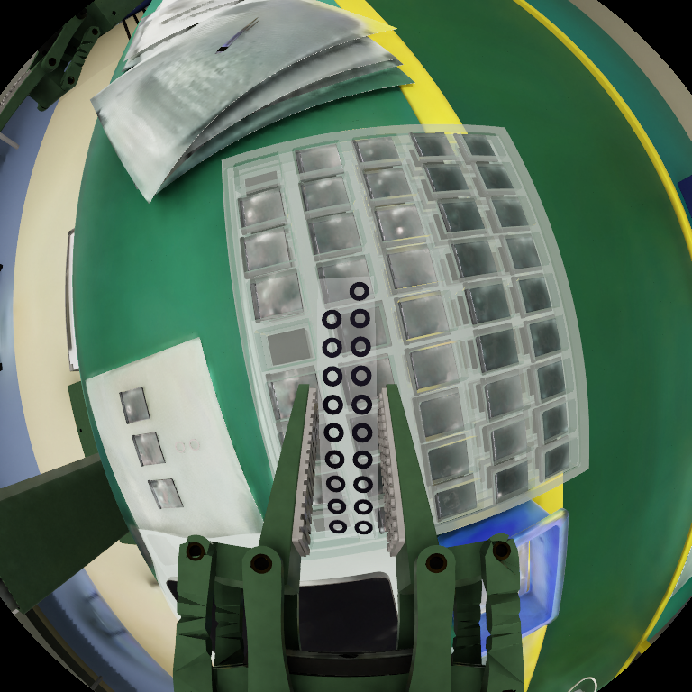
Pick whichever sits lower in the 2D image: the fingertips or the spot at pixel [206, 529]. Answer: The spot at pixel [206, 529] is lower in the 2D image.
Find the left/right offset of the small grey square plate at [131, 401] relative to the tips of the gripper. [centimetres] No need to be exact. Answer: Roughly 17 cm left.
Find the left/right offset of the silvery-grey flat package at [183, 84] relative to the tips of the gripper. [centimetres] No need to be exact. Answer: Roughly 14 cm left.
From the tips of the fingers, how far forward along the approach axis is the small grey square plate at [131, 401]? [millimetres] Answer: Looks like 38 mm.
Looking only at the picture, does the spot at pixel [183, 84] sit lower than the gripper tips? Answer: No.
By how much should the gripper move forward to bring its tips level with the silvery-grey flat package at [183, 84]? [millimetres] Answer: 168 mm forward.
